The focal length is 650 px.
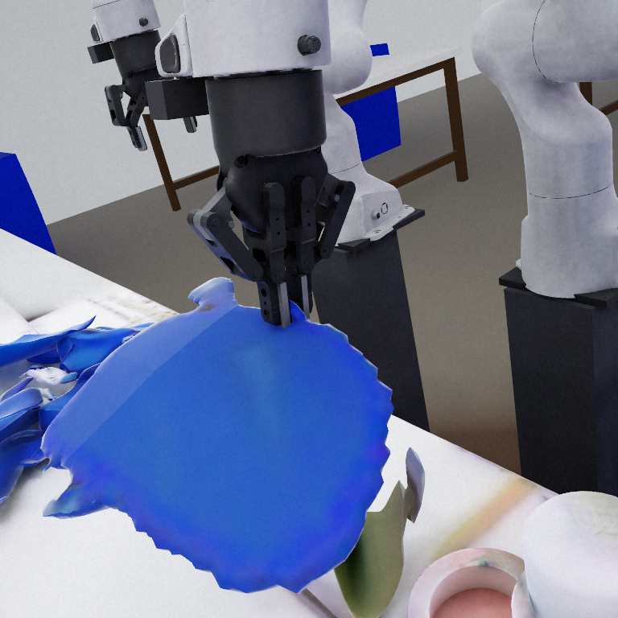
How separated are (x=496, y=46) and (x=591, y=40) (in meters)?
0.135

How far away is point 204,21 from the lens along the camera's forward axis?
0.373 m

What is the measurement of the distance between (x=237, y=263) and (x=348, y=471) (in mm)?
151

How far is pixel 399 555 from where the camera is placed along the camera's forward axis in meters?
0.539

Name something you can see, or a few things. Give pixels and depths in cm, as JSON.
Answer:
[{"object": "blue pouch", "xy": [245, 418], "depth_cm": 40.0}]

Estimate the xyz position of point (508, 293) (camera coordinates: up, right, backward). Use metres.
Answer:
(0.023, 0.298, -0.970)

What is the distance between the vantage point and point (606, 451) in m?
0.992

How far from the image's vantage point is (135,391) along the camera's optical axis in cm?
47.1

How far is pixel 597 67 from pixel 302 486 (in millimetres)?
632

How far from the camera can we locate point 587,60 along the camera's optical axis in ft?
2.434

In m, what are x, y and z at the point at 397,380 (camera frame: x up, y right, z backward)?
(-0.156, 0.193, -1.422)

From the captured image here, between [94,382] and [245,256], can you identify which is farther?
[94,382]

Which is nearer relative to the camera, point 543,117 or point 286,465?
point 286,465

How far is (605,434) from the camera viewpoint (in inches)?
38.46

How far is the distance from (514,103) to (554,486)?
62.3 centimetres

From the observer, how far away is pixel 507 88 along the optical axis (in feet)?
2.769

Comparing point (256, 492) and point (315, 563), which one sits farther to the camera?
point (256, 492)

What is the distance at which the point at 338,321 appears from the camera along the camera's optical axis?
137.2cm
